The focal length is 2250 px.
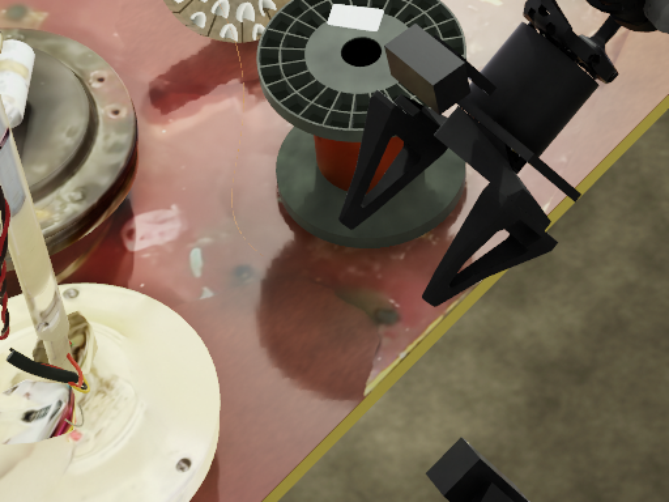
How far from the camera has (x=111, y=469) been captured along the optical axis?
4.811 feet

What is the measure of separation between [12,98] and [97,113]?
0.273 feet

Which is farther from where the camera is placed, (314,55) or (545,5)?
(314,55)

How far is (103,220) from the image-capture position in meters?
1.627

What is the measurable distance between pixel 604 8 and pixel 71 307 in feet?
1.596

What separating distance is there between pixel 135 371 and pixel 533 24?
39.7 cm

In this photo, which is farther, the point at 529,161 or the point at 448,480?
the point at 529,161

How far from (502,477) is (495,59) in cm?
31.5

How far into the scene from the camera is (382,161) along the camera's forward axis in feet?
5.321

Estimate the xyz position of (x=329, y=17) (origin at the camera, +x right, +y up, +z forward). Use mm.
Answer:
(-3, 167, 1611)

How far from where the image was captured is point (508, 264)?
127.0 cm

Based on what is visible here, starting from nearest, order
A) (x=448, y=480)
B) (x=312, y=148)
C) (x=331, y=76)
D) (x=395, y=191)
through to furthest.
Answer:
(x=448, y=480), (x=395, y=191), (x=331, y=76), (x=312, y=148)

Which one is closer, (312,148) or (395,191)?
(395,191)

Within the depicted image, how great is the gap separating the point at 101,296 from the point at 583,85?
1.488 feet

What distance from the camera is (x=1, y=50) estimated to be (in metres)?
1.610

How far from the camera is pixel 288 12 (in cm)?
162.7

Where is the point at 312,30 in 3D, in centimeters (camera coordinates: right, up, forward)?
(-1.5, 15.7, 160.7)

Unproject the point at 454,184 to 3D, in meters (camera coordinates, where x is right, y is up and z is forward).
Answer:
(0.088, 0.049, 1.662)

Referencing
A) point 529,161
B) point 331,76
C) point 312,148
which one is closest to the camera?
point 529,161

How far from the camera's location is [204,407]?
1506 millimetres

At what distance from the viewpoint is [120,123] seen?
64.76 inches

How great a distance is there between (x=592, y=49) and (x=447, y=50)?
0.316 ft

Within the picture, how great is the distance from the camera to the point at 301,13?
5.344 feet
